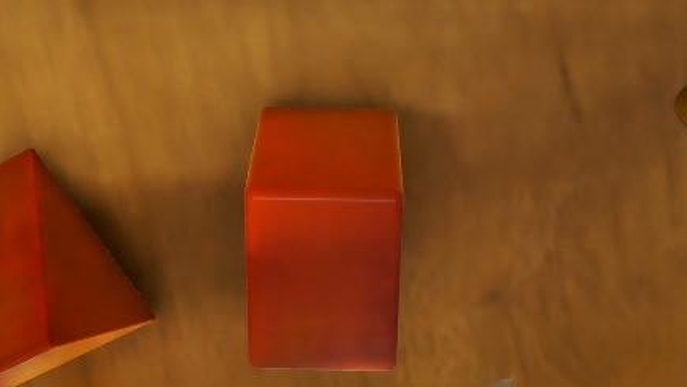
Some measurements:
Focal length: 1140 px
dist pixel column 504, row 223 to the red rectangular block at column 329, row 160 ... 5.1 cm
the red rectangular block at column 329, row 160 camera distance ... 20.0 cm
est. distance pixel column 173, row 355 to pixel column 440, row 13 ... 9.6 cm
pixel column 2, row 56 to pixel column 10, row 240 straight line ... 3.6 cm
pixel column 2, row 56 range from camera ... 22.0 cm
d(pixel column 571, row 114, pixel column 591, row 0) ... 2.3 cm
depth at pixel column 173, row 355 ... 25.2 cm
